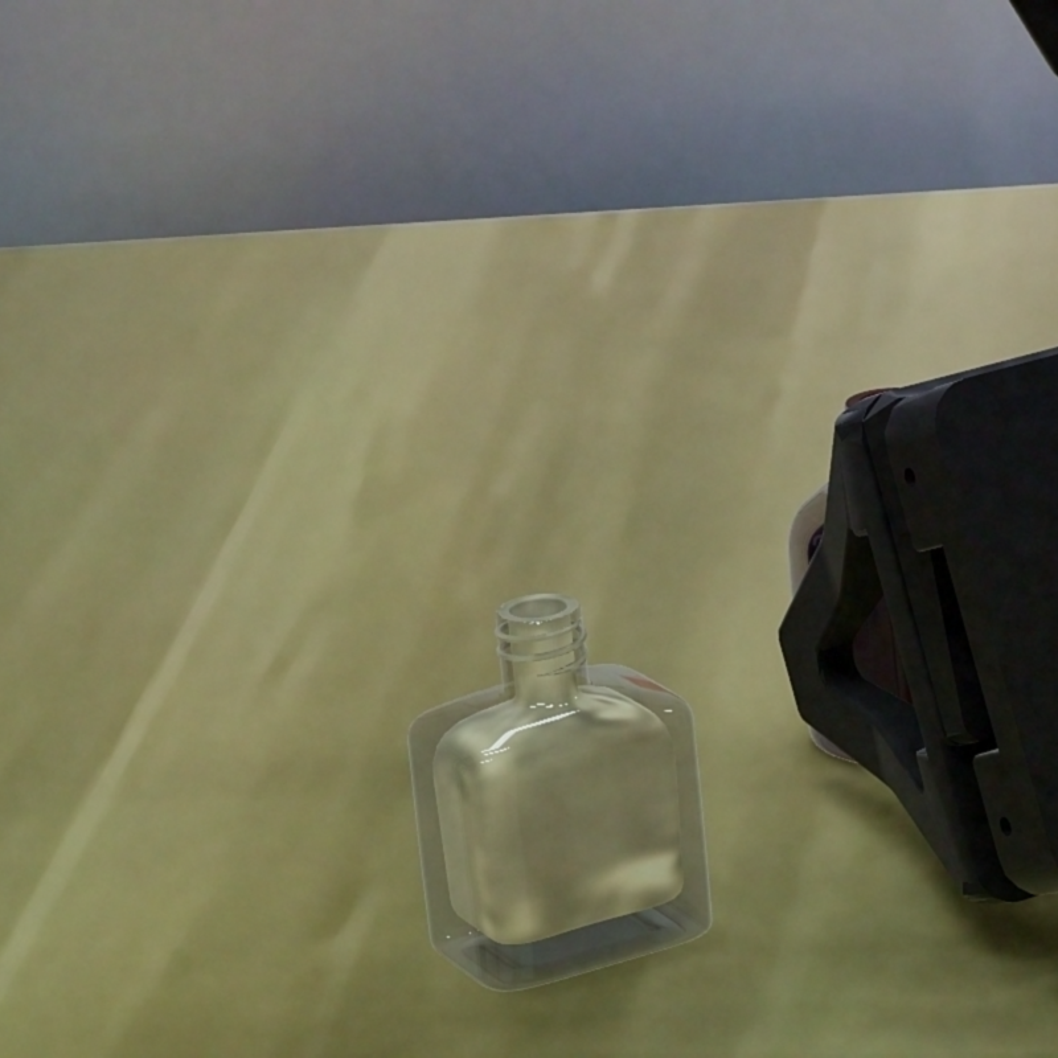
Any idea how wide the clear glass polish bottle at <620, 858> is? 3.8cm
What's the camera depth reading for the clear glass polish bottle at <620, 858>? 64.8cm
